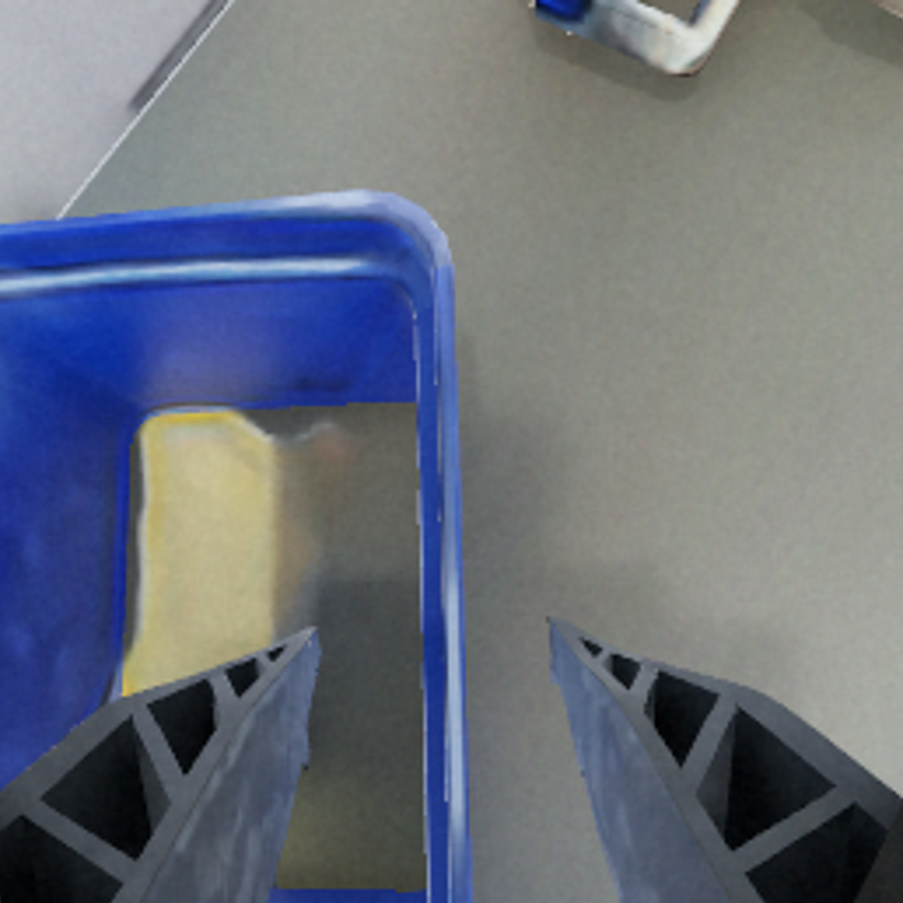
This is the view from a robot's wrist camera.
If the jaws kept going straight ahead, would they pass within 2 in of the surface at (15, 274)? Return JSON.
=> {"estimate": false}
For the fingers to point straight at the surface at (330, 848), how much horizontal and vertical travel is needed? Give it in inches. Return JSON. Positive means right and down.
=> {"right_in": -1.0, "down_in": 2.9}
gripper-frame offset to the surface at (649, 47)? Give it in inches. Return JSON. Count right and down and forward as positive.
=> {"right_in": 2.3, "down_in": -4.8, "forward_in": 4.8}
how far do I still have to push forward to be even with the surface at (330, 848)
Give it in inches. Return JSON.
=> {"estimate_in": 1.8}
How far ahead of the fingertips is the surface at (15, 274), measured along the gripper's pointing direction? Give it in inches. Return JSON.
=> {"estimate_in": 1.3}
